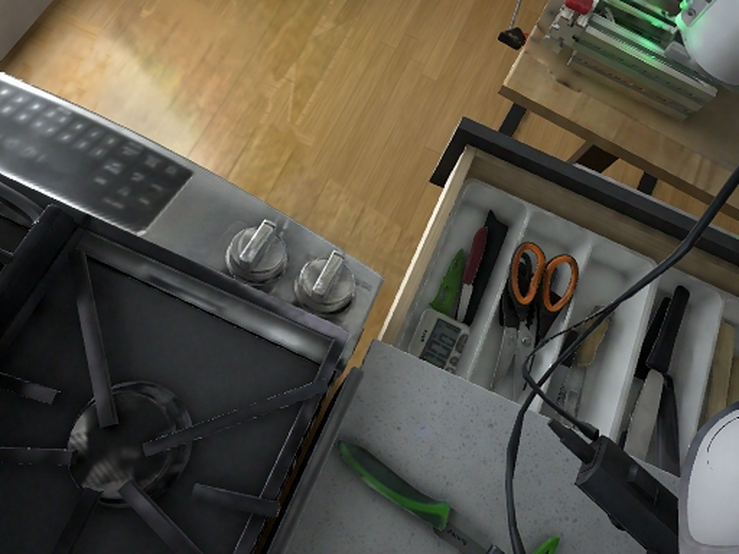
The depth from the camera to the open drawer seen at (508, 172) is 24.8 inches.
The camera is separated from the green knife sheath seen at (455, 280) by 26.2 inches.
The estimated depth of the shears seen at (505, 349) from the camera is 24.5 inches.
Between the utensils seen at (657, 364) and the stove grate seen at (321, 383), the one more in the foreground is the stove grate.
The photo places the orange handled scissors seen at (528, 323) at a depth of 24.8 inches.
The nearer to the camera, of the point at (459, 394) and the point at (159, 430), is the point at (159, 430).
